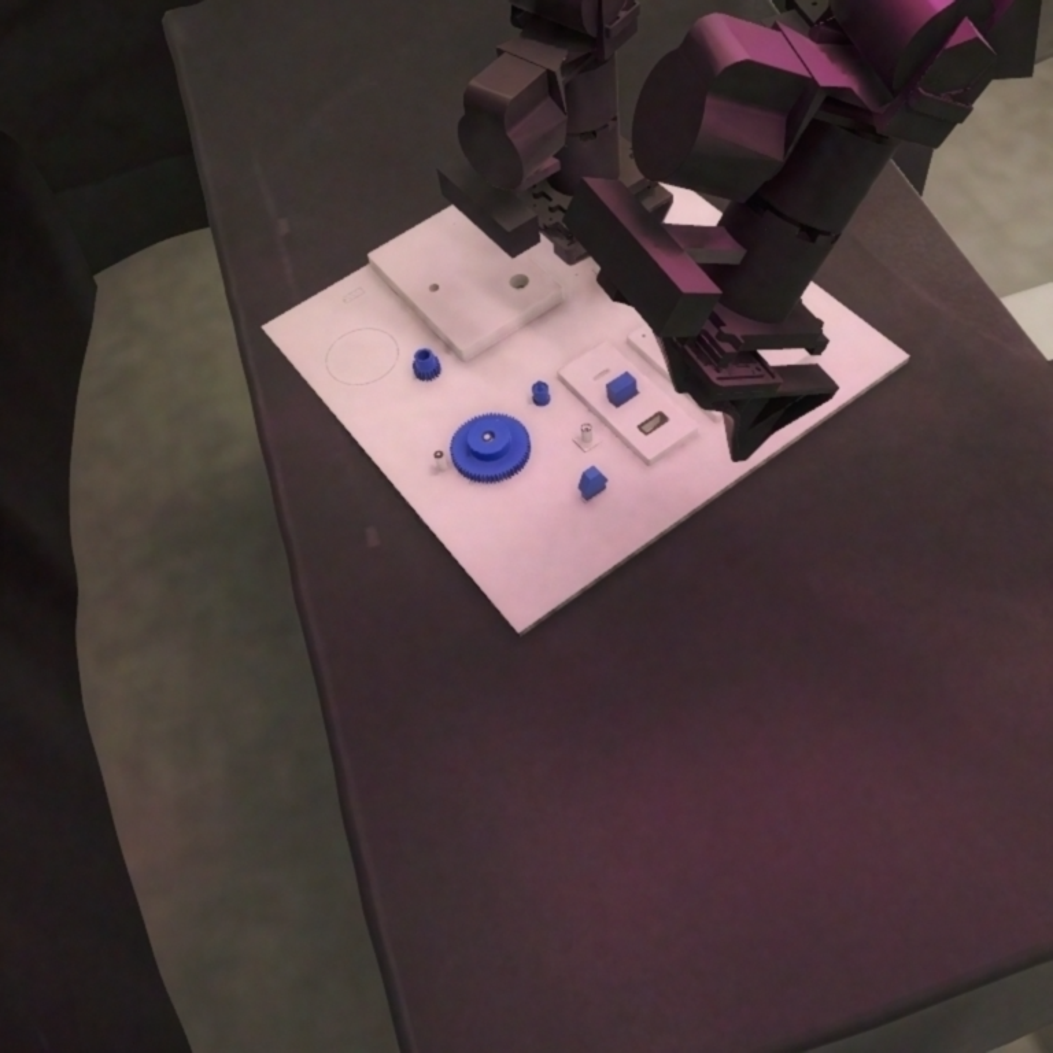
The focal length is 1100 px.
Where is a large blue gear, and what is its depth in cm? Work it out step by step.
Location: (501, 453)
Edge pixels: (449, 448), (530, 448)
Size in pixels = 530 - 449 = 81 px
Actual size ≈ 6.3 cm
Depth = focal length · actual size / size in pixels = 1100 · 6.3 / 81 = 85.6 cm
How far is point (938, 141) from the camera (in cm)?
49.2
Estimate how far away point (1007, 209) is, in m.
1.964
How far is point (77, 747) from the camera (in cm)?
151.2
